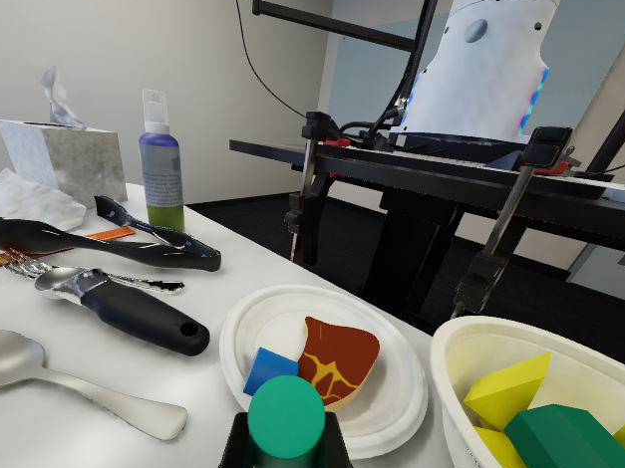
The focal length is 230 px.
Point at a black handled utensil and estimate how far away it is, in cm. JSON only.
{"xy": [67, 283], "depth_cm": 19.8}
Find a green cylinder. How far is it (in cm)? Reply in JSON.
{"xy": [295, 407], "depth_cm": 8.6}
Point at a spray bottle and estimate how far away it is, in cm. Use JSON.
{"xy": [161, 208], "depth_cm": 33.9}
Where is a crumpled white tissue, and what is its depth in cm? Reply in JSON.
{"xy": [41, 203], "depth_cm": 33.7}
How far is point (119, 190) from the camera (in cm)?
46.4
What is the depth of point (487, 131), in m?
0.29
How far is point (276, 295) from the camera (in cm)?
24.2
